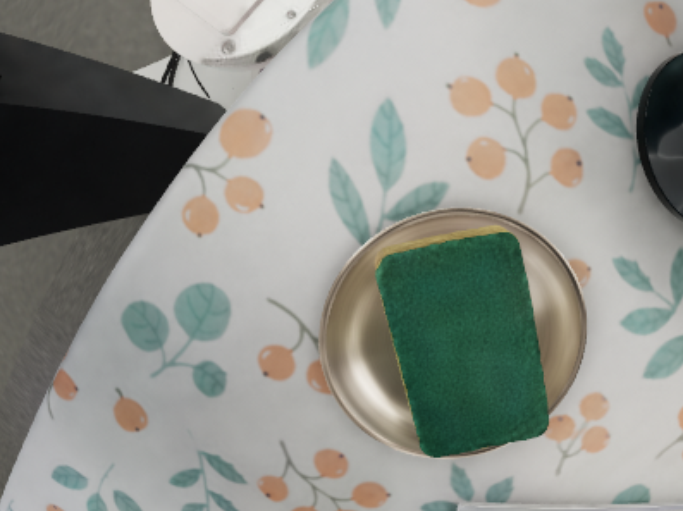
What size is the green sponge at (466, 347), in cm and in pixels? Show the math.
Real size: about 10.8 cm
Edges: (442, 234), (487, 447)
Apparent size = sqrt((487 - 442)^2 + (447 - 234)^2) = 218 px
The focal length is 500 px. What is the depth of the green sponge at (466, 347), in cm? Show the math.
Depth = focal length * real size / apparent size = 500 * 10.8 / 218 = 24.8 cm
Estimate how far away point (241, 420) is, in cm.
27.9
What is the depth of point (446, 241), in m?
0.22
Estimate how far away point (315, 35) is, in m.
0.22
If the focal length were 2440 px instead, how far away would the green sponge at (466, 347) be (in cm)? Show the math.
Depth = focal length * real size / apparent size = 2440 * 10.8 / 218 = 120.9 cm
